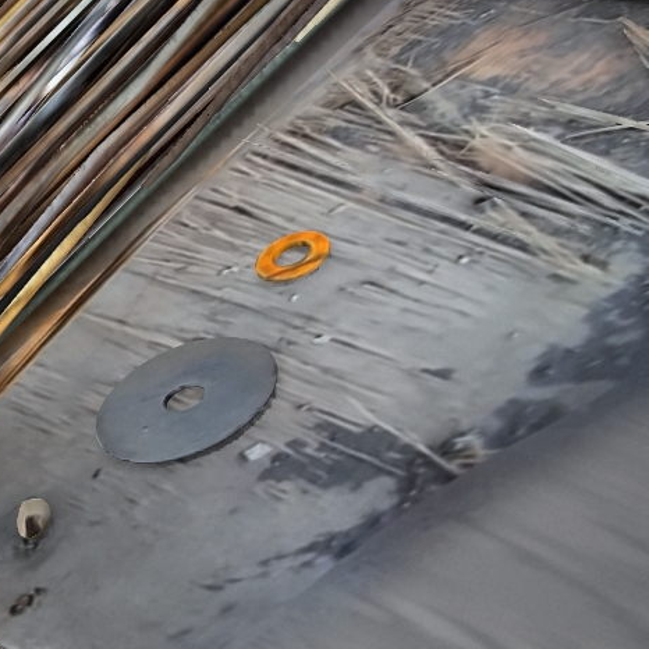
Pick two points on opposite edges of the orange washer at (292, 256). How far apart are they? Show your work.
Real size ≈ 3.9 cm
Endpoints: (257, 274), (327, 239)
Size in pixels = √((327 - 257)² + (274 - 239)²) = 78 px
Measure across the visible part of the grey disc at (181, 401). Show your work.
Real size ≈ 9.4 cm
Endpoints: (97, 440), (275, 359)
Size in pixels = √((275 - 97)² + (440 - 359)²) = 196 px
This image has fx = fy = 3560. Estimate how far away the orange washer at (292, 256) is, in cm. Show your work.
Depth = focal length × real size / size in pixels = 3560 × 3.9 / 78 = 178.0 cm
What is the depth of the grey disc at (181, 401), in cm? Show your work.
Depth = focal length × real size / size in pixels = 3560 × 9.4 / 196 = 170.7 cm
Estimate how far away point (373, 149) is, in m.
1.84
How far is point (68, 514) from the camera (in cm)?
168.3
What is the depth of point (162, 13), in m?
1.93
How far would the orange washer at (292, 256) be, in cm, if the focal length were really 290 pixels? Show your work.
Depth = focal length × real size / size in pixels = 290 × 3.9 / 78 = 14.5 cm
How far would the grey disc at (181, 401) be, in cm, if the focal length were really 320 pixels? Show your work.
Depth = focal length × real size / size in pixels = 320 × 9.4 / 196 = 15.3 cm
